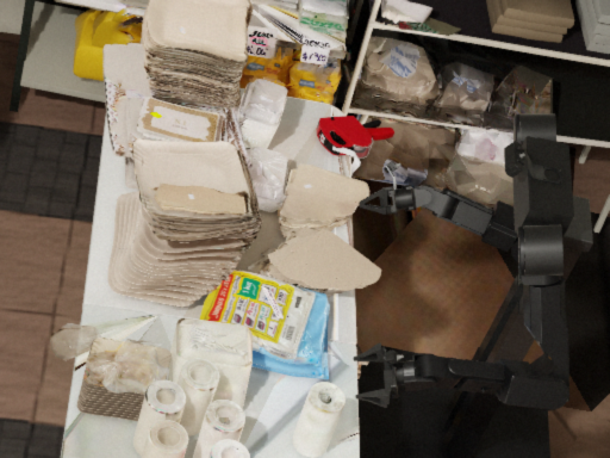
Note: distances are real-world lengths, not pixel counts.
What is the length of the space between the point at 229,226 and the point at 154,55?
639mm

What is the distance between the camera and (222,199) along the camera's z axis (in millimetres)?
3981

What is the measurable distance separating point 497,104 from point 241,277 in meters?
1.63

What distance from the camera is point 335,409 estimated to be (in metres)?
3.78

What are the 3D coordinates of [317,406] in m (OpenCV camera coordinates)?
(0.030, 0.427, 3.778)

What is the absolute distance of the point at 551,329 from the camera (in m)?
3.81

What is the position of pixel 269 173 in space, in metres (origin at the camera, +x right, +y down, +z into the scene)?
(-0.099, -0.157, 4.431)

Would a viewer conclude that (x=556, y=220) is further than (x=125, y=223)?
No

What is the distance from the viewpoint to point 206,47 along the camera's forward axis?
14.204 feet

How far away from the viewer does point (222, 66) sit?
14.229 feet

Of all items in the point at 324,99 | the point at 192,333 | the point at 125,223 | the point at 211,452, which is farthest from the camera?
the point at 324,99

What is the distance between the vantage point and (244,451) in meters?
3.64

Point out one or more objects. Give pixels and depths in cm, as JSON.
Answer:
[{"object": "large cardboard tray", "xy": [213, 167], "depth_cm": 412.3}, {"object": "beige cardboard sheet", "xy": [336, 261], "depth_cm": 424.8}, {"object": "blue pack", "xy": [307, 342], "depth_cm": 404.2}]

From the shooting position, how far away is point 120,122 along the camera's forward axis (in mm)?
4349

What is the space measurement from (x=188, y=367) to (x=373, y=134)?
124.3 cm

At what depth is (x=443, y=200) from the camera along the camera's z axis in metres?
4.24

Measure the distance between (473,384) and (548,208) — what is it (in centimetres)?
46.7

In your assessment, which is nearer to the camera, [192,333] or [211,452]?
[211,452]
